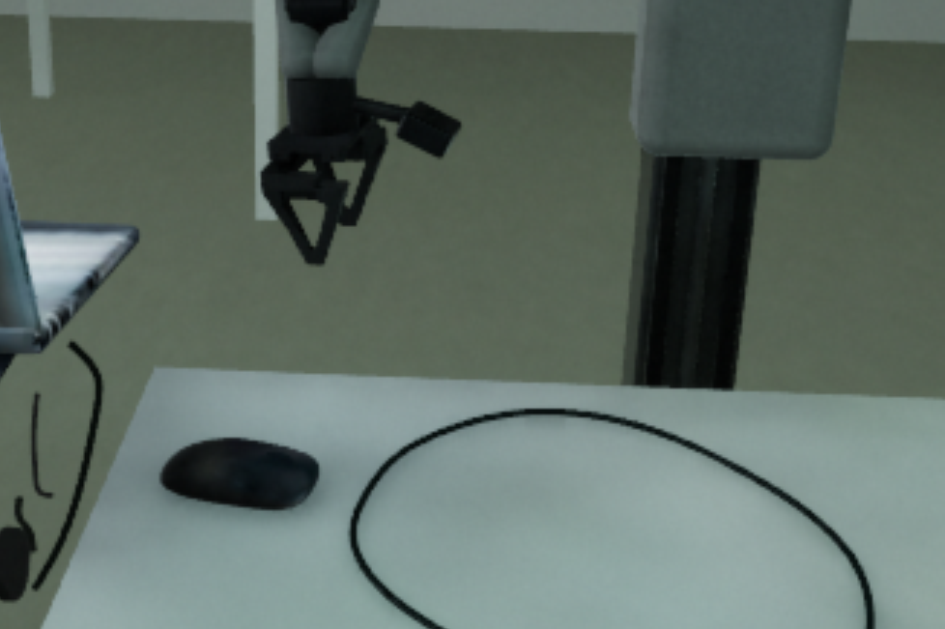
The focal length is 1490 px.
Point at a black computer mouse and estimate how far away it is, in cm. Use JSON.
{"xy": [279, 476], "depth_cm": 106.1}
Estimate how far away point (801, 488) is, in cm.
110.4
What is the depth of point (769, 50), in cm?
125.0
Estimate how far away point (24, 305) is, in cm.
96.8
